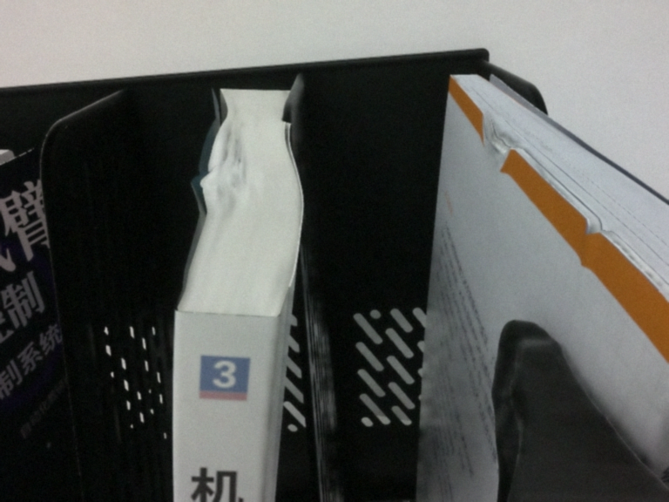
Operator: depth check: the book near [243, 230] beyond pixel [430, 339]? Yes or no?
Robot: no
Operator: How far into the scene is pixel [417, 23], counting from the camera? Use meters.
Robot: about 0.313 meters
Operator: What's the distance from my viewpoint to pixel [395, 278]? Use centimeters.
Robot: about 30.6 centimeters
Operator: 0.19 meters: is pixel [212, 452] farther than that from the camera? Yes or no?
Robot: no
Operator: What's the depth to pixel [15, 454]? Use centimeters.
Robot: about 23.6 centimeters
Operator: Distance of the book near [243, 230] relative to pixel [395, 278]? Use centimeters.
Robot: about 20.6 centimeters
